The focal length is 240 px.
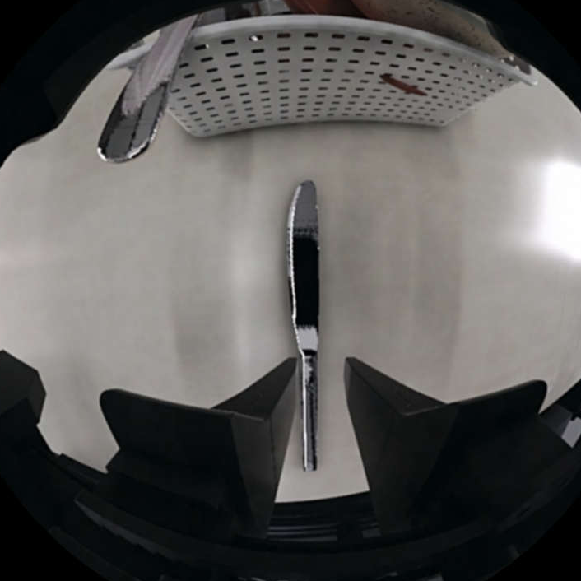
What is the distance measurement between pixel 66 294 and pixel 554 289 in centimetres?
47.4

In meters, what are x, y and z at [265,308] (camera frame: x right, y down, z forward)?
(-0.015, 0.011, 0.147)

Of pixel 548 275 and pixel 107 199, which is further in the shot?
pixel 548 275

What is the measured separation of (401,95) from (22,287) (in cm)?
34.7

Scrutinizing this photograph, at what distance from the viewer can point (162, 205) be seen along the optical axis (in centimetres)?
13.5

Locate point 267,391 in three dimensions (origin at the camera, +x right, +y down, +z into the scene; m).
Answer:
(-0.007, 0.029, 0.066)

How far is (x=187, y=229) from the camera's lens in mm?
138

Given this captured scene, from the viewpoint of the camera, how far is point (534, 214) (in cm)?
14.3

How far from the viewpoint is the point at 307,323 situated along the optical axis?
0.477 feet

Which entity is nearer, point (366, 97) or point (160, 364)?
point (366, 97)

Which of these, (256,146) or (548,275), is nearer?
(256,146)

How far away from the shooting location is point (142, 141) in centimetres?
4.5

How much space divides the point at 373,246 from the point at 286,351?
0.279ft

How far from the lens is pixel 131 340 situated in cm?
14.7

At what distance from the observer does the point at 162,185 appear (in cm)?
13.3

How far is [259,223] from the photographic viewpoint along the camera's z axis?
0.139m

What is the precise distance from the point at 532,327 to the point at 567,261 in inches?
4.35
